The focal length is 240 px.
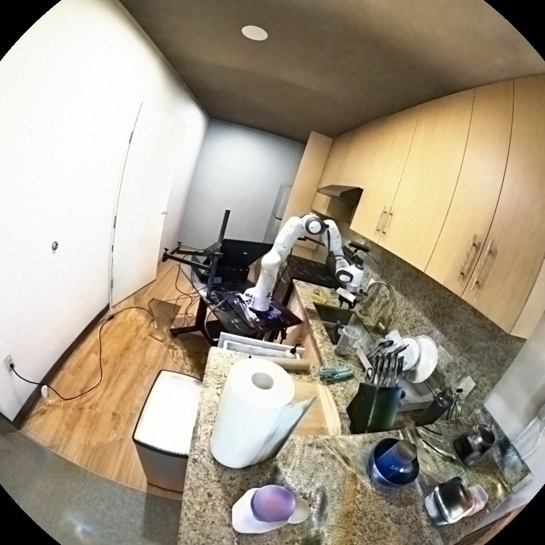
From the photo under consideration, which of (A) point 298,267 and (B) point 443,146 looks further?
(A) point 298,267

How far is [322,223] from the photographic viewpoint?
1279 millimetres

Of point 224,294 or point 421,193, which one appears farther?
point 224,294

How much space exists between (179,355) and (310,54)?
8.415ft

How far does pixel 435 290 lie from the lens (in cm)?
120.3

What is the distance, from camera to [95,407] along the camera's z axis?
1.11m

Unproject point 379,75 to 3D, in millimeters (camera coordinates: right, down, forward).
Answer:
(687, -1270, 1047)

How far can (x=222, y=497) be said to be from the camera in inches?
13.56

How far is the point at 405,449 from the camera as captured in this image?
1.427ft

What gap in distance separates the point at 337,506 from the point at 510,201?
1133 millimetres

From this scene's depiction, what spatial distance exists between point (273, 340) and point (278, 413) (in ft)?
6.70

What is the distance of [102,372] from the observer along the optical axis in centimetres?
140.1

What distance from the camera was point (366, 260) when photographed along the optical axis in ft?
6.84

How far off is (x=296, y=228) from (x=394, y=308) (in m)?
0.93

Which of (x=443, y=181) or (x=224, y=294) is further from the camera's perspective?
(x=224, y=294)

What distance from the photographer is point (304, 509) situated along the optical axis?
316 millimetres

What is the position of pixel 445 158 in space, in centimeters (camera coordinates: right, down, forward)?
(91.4, -60.2, 92.4)
